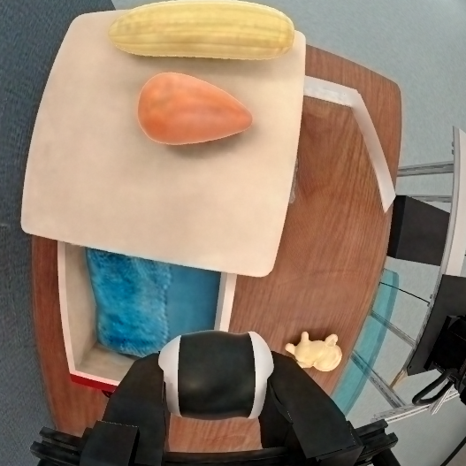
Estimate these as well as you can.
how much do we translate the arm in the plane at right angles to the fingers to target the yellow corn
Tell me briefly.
0.022 m to the left and 0.141 m up, roughly.
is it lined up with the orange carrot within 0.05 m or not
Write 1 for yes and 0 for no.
0
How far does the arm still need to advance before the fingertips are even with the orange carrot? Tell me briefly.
Roughly 0.018 m ahead of the tips.
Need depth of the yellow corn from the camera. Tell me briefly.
Looks like 0.086 m.
